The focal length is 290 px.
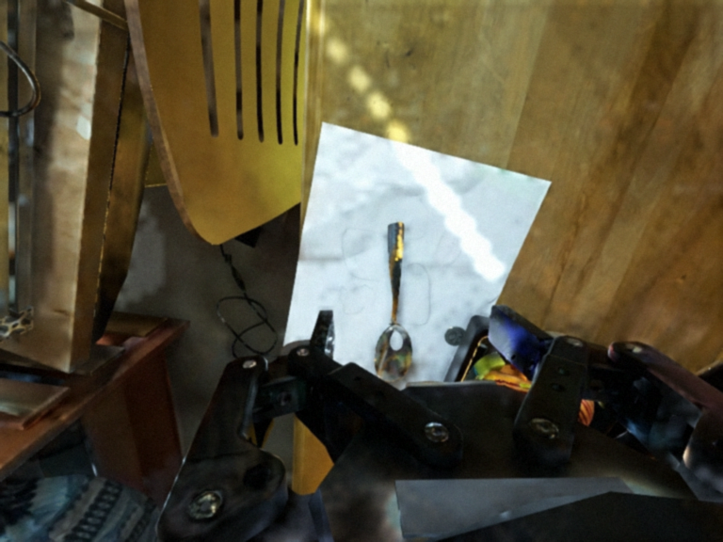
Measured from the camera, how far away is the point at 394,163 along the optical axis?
0.875 feet

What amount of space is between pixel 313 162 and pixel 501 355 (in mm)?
290

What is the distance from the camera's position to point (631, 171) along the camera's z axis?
0.852ft

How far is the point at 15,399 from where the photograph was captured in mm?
783

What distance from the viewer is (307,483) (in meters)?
0.431

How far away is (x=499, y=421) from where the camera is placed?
78 millimetres

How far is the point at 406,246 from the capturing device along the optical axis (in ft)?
0.958

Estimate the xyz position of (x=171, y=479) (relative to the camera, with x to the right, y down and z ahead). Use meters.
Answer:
(-0.942, 1.036, 1.437)

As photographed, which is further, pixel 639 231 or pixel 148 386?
pixel 148 386

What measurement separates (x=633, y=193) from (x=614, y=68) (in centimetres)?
10.8

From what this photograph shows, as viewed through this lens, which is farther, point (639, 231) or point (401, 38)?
point (639, 231)

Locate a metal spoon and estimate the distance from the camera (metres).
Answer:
[391, 368], 0.338 metres

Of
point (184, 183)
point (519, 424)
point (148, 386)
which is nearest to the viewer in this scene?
point (519, 424)

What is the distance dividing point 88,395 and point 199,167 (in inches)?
38.61

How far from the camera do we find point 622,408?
108 mm

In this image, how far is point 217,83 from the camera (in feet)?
0.899

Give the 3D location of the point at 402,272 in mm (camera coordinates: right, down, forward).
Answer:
(43, 1, 301)

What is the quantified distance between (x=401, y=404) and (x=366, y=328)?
258mm
